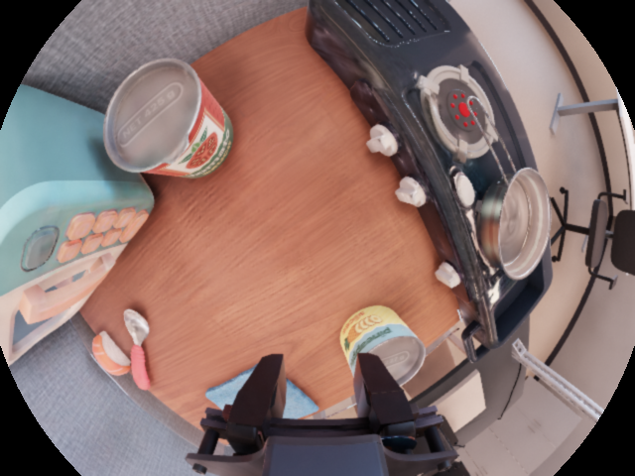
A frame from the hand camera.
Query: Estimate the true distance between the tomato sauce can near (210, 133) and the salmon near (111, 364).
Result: roughly 10.8 in
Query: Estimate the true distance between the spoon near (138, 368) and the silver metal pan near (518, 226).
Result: roughly 17.0 in
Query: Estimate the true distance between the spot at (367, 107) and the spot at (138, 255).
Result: roughly 9.4 in
